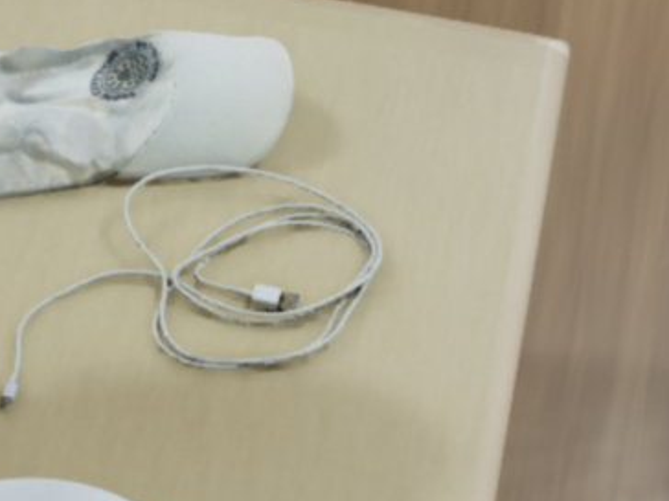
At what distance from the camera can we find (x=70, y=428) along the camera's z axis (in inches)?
96.71

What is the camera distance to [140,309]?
2554 millimetres

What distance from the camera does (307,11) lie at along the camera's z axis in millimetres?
2834

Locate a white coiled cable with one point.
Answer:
(269, 301)

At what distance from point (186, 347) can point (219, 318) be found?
0.04 metres

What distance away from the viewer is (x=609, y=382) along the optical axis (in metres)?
3.78

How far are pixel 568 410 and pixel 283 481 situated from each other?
1325 millimetres

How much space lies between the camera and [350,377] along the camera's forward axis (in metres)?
2.53

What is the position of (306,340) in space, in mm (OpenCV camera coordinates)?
(-17, 55, 2550)

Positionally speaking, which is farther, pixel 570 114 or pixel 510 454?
pixel 570 114

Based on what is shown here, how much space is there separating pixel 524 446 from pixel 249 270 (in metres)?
1.13

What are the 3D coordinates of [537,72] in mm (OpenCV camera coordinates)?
(137, -120, 2810)

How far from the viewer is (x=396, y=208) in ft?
8.76

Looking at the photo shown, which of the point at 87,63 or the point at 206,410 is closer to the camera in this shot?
the point at 206,410

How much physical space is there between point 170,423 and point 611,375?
1.37m

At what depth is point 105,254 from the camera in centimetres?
259.4

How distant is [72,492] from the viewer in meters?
1.98
